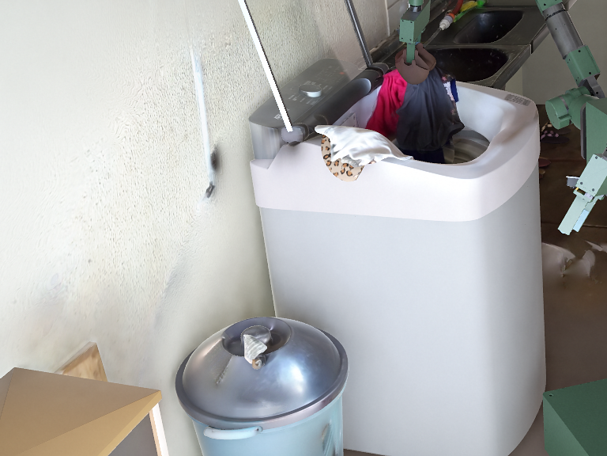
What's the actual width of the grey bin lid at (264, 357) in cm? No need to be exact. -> 46 centimeters
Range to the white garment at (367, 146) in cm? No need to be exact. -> 284 centimeters
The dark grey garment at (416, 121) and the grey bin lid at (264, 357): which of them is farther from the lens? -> the dark grey garment
